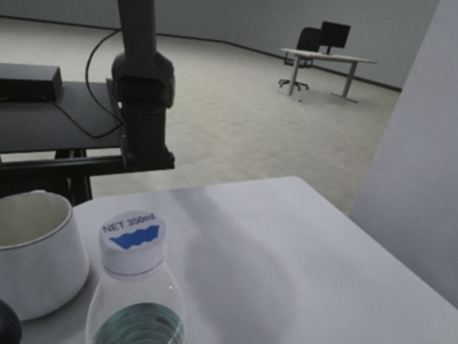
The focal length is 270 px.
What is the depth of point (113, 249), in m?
0.12
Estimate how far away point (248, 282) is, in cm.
32.6
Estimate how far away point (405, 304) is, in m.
0.33
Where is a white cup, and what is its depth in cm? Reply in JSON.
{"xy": [42, 225], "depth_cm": 30.5}
